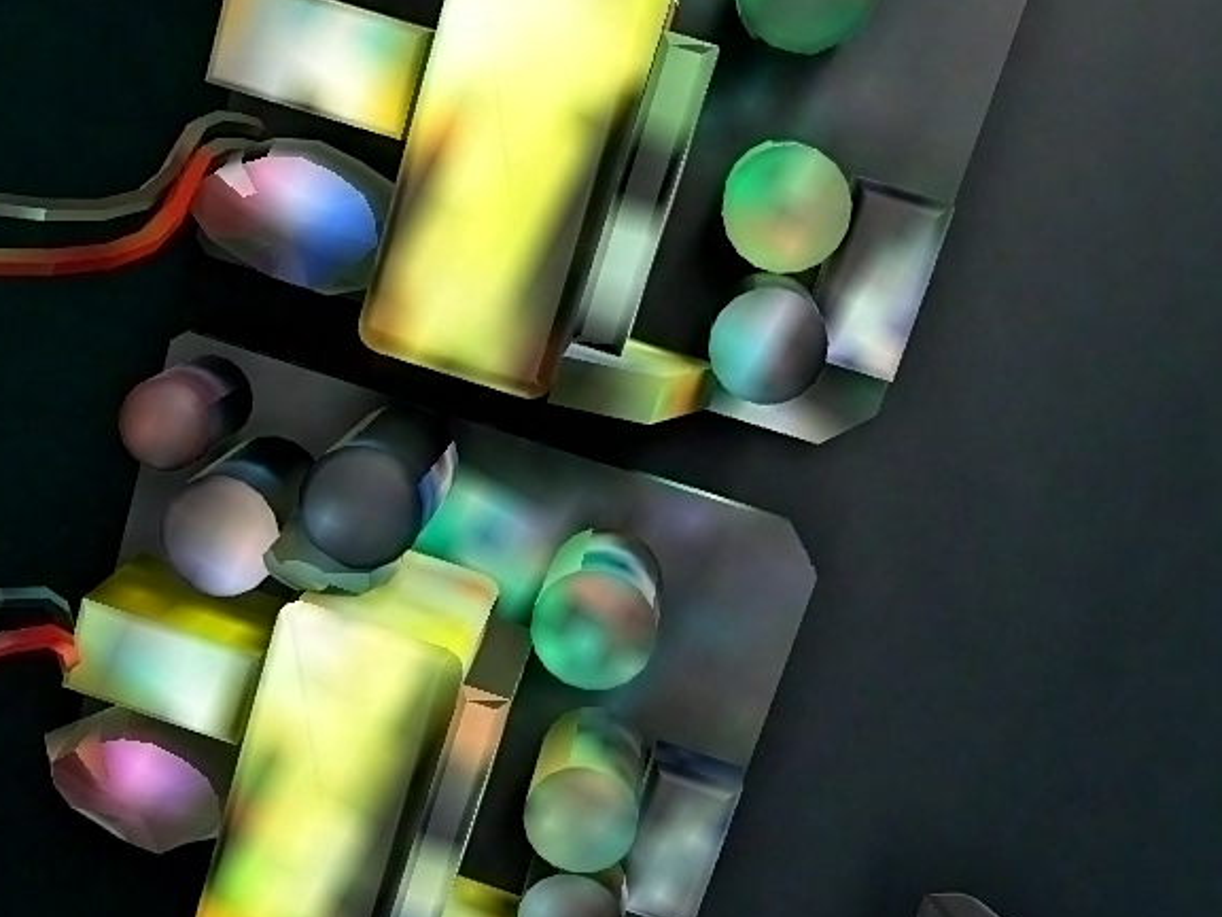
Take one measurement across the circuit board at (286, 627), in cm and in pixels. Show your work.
True span ≈ 3.4 cm
Endpoints: (212, 853), (368, 384)
Span in the image = √((368 − 212)² + (853 − 384)²) = 494 px
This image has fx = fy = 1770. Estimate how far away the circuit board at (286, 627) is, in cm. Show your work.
Depth = focal length × true span / span in the image = 1770 × 3.4 / 494 = 12.2 cm
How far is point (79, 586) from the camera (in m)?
0.14
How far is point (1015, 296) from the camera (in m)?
0.12
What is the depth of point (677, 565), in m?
0.12
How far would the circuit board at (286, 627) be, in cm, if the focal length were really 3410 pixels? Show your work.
Depth = focal length × true span / span in the image = 3410 × 3.4 / 494 = 23.5 cm
